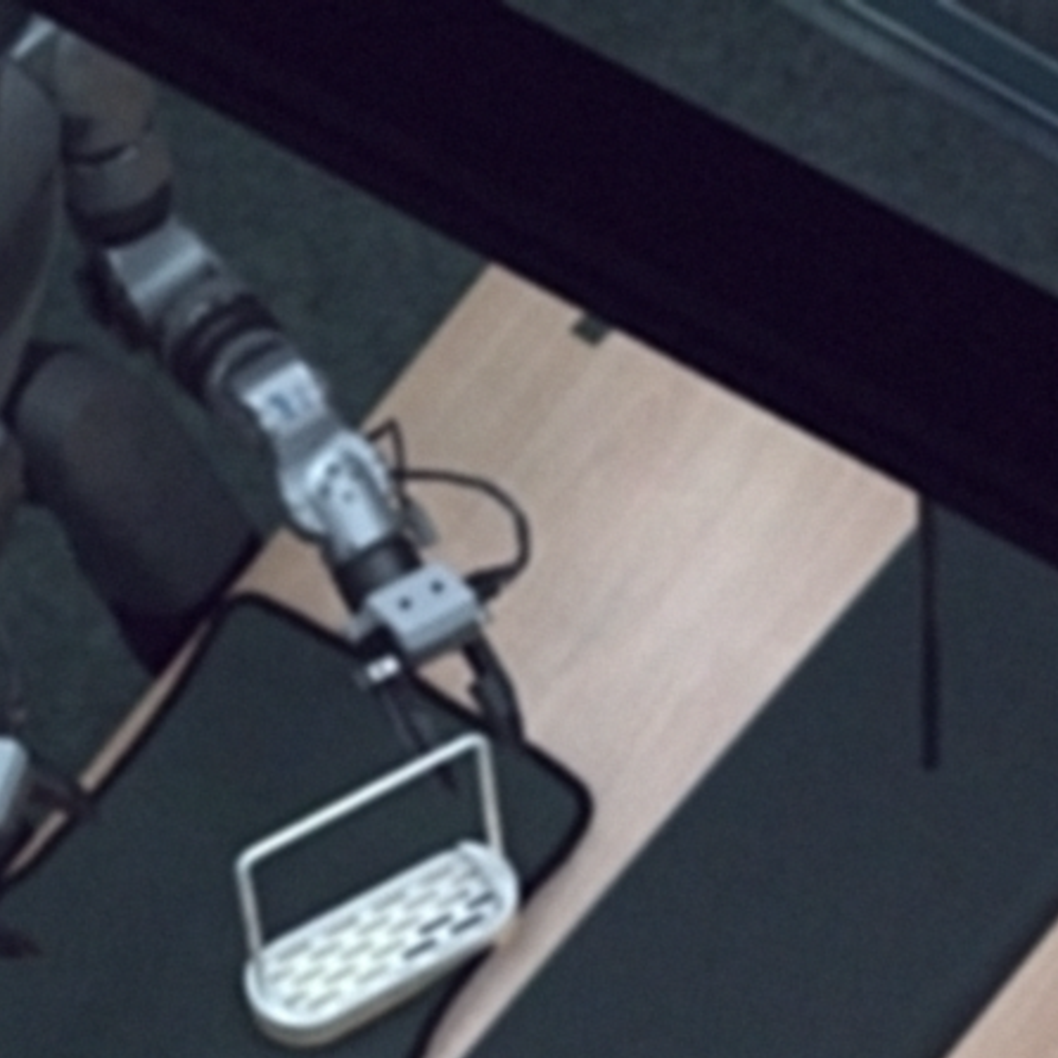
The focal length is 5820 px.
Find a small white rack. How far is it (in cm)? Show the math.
Pixel: (352, 942)
Opposite edges: (247, 967), (500, 834)
Size in the image = √((500 − 247)² + (967 − 834)²) = 286 px
True size ≈ 16.2 cm
Distance = focal length × true size / size in the image = 5820 × 16.2 / 286 = 329.7 cm
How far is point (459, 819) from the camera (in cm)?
338.2
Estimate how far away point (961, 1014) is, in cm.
171.8
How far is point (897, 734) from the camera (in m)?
1.749
